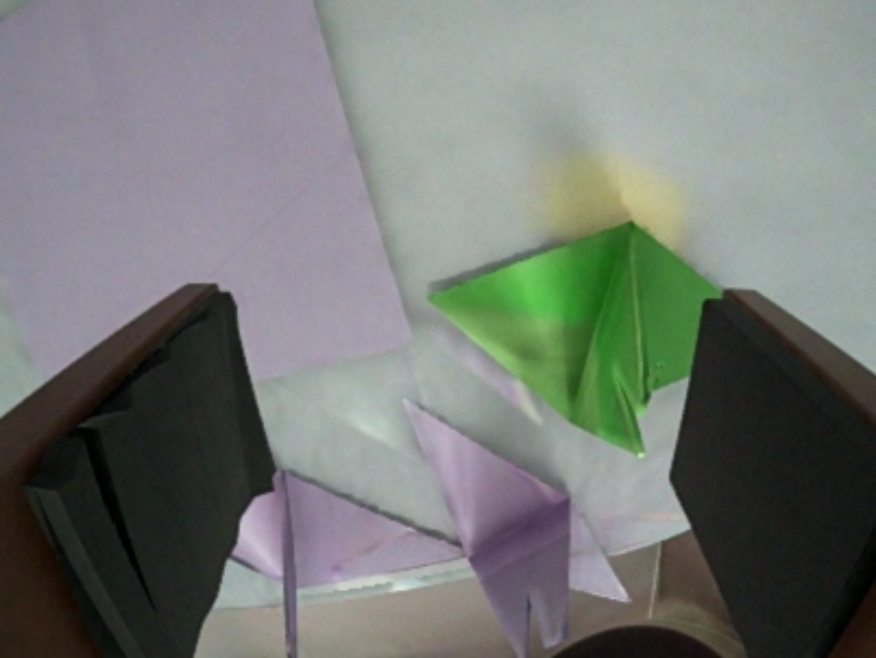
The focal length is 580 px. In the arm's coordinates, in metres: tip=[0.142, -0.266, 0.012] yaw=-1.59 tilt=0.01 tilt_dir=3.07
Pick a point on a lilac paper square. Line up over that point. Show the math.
Lilac paper square: at (214, 33)
Where the gripper would land: (468, 208)
Gap right in the image ≈ -0.072 m
Gap up in the image ≈ 0.056 m
Image right, in the arm's axes = (cos(yaw), sin(yaw)) = (cos(-1.59), sin(-1.59)) = (-0.019, -1.000)
Image up, in the arm's axes = (-sin(yaw), cos(yaw)) = (1.000, -0.019)
Move = gap right × image right + gap up × image up = -0.072 × (-0.019, -1.000) + 0.056 × (1.000, -0.019) = (0.057, 0.071) m
New position = tip + move = (0.142, -0.266) + (0.057, 0.071) = (0.199, -0.195) m
Length of the move = √(0.057² + 0.071²) = 0.091 m
Already lined up (within 0.02 m)? 0.091 ≥ 0.02, so no
